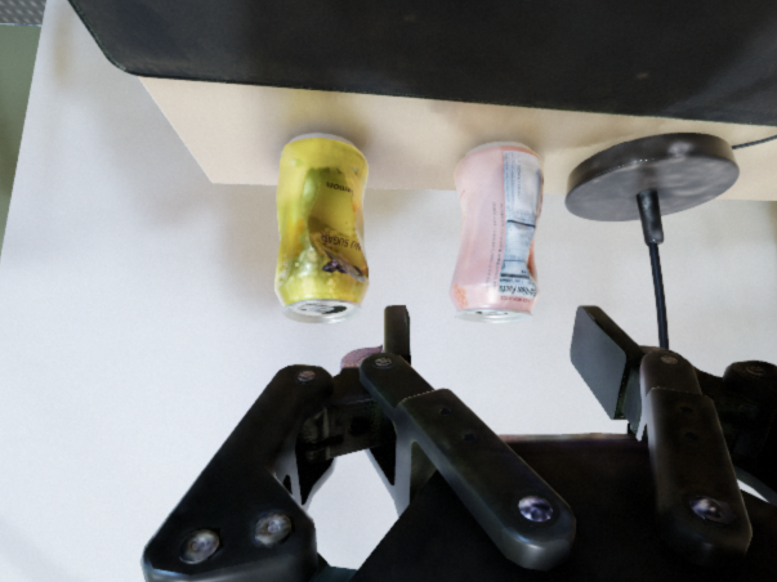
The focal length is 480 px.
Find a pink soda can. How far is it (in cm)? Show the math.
Location: (508, 171)
Edge pixels: (492, 322), (499, 141)
Size in the image = √((499 − 492)² + (322 − 141)²) = 181 px
Physical size ≈ 12.9 cm
Depth = focal length × physical size / size in the image = 480 × 12.9 / 181 = 34.2 cm
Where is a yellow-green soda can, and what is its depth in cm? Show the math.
Location: (326, 295)
Edge pixels: (322, 134), (322, 322)
Size in the image = 322 − 134 = 188 px
Physical size ≈ 13.0 cm
Depth = focal length × physical size / size in the image = 480 × 13.0 / 188 = 33.2 cm
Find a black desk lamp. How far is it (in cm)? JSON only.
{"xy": [659, 179], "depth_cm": 35.0}
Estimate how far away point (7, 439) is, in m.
0.645
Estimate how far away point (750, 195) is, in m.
0.428
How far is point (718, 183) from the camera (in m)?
0.357
